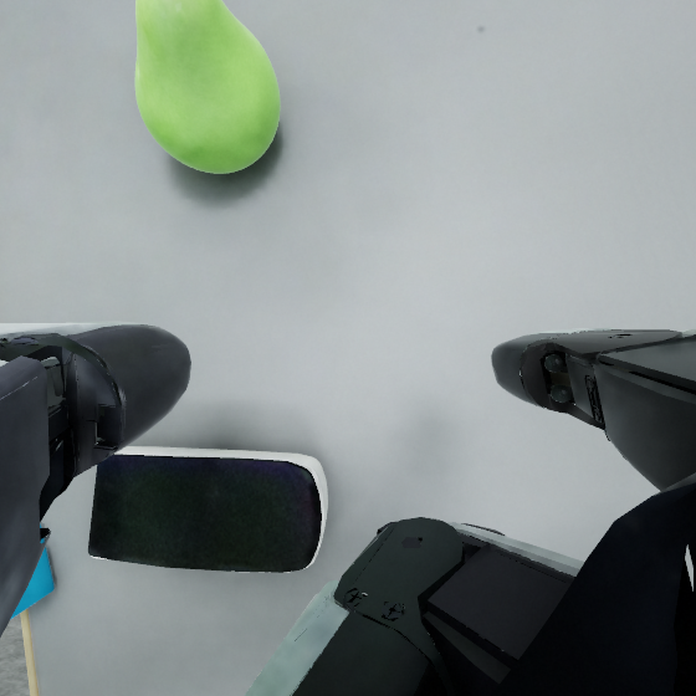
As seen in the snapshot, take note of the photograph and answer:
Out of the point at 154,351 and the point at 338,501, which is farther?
the point at 338,501

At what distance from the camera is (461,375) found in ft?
0.62

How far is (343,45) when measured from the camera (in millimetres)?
207

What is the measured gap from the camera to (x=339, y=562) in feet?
0.61

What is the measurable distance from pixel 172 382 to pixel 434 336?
14.4 centimetres

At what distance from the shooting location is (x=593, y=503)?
0.18 m

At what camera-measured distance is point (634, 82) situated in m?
0.20

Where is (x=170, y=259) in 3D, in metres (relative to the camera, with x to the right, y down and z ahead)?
(-0.110, -0.055, 0.204)

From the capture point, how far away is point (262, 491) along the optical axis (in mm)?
164

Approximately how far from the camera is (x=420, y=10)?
20.6 centimetres

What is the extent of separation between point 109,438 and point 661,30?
1.103 ft

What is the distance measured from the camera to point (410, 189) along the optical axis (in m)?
0.20

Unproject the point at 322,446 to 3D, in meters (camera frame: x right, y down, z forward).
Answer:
(-0.015, 0.056, 0.192)

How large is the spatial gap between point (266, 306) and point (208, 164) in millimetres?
81

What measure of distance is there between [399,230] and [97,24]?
249mm

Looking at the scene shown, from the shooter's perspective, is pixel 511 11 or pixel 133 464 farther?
pixel 511 11

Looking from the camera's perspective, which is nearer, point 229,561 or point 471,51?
point 229,561
